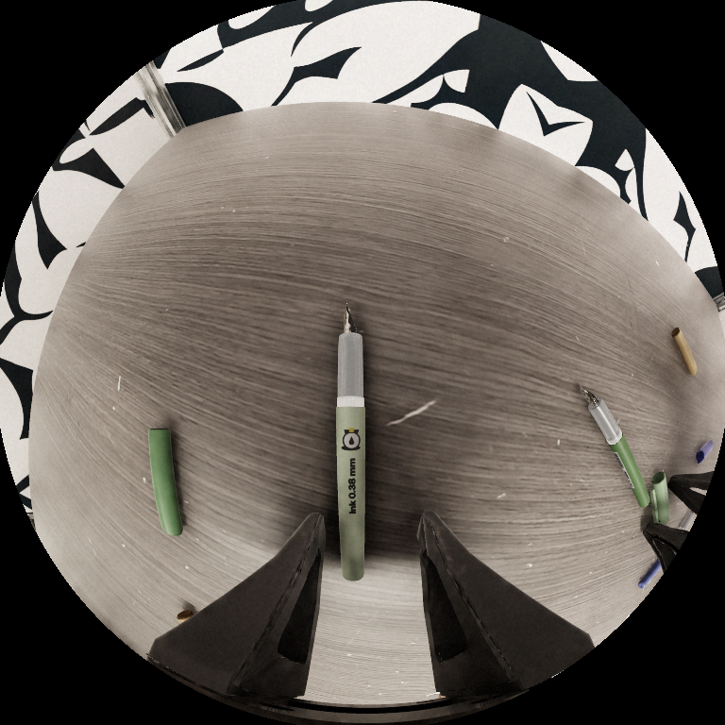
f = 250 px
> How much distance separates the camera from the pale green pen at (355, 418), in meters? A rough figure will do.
0.10 meters.
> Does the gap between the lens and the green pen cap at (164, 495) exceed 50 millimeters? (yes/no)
Yes.
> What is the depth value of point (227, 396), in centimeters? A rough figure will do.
11 centimeters.
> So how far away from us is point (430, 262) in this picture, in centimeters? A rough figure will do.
13 centimeters.
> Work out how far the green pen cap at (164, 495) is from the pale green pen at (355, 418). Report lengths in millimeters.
108 millimeters.
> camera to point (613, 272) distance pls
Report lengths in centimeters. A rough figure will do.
13 centimeters.
